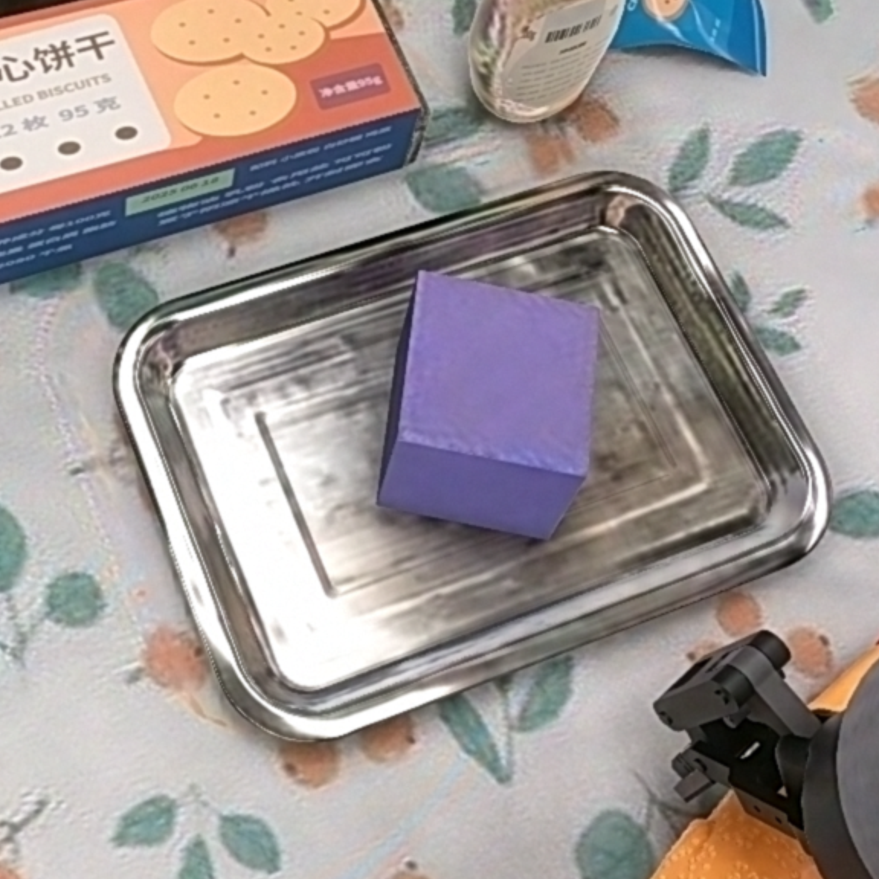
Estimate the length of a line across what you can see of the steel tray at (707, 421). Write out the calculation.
Actual span ≈ 25.4 cm
Opposite edges: (169, 550), (756, 337)
Span in the image = √((756 − 169)² + (550 − 337)²) = 624 px
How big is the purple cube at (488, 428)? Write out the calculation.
Actual span ≈ 9.5 cm
Opposite edges: (469, 524), (516, 290)
Span in the image = √((516 − 469)² + (524 − 290)²) = 239 px
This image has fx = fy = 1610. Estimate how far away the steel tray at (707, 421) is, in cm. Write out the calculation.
Depth = focal length × actual span / span in the image = 1610 × 25.4 / 624 = 65.5 cm
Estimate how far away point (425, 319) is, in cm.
59.3
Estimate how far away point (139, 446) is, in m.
0.619
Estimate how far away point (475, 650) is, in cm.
59.5
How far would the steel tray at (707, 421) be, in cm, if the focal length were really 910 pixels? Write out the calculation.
Depth = focal length × actual span / span in the image = 910 × 25.4 / 624 = 37.0 cm
